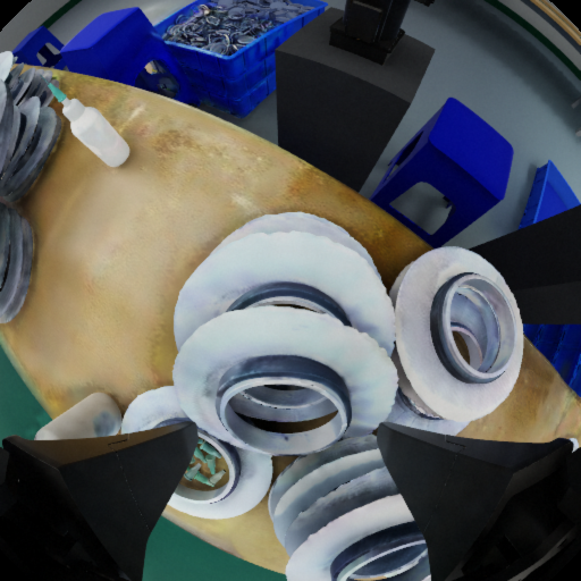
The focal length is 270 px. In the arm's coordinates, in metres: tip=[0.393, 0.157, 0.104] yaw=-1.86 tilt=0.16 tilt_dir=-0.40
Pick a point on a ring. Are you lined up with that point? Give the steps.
Ring: pixel (292, 354)
Where the gripper would land: (286, 404)
Error right in the image ≈ 0.002 m
Error up in the image ≈ 0.034 m
Image right, in the arm's axes = (cos(yaw), sin(yaw)) = (cos(-1.86), sin(-1.86)) = (-0.285, -0.958)
Image up, in the arm's axes = (-sin(yaw), cos(yaw)) = (0.958, -0.285)
Move = error right * image right + error up * image up = 0.002 * (-0.285, -0.958) + 0.034 * (0.958, -0.285) = (0.032, -0.012) m
New position = tip + move = (0.393, 0.157) + (0.032, -0.012) = (0.425, 0.145) m
Length of the move = sqrt(0.032^2 + (-0.012)^2) = 0.034 m
Lined up (within 0.02 m)? 0.034 >= 0.02, so no
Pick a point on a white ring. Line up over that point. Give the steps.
White ring: pixel (424, 287)
Where the gripper would land: (286, 404)
Error right in the image ≈ 0.081 m
Error up in the image ≈ 0.066 m
Image right, in the arm's axes = (cos(yaw), sin(yaw)) = (cos(-1.86), sin(-1.86)) = (-0.285, -0.958)
Image up, in the arm's axes = (-sin(yaw), cos(yaw)) = (0.958, -0.285)
Move = error right * image right + error up * image up = 0.081 * (-0.285, -0.958) + 0.066 * (0.958, -0.285) = (0.040, -0.096) m
New position = tip + move = (0.393, 0.157) + (0.040, -0.096) = (0.433, 0.061) m
Length of the move = sqrt(0.040^2 + (-0.096)^2) = 0.104 m
Lined up to begin with (within 0.02 m)? 0.104 >= 0.02, so no
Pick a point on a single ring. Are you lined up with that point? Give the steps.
Single ring: pixel (227, 498)
Where the gripper would land: (286, 404)
Error right in the image ≈ -0.042 m
Error up in the image ≈ -0.082 m
Image right, in the arm's axes = (cos(yaw), sin(yaw)) = (cos(-1.86), sin(-1.86)) = (-0.285, -0.958)
Image up, in the arm's axes = (-sin(yaw), cos(yaw)) = (0.958, -0.285)
Move = error right * image right + error up * image up = -0.042 * (-0.285, -0.958) + (-0.082) * (0.958, -0.285) = (-0.067, 0.064) m
New position = tip + move = (0.393, 0.157) + (-0.067, 0.064) = (0.326, 0.221) m
Length of the move = sqrt((-0.067)^2 + 0.064^2) = 0.093 m
Lined up (within 0.02 m)? 0.093 >= 0.02, so no
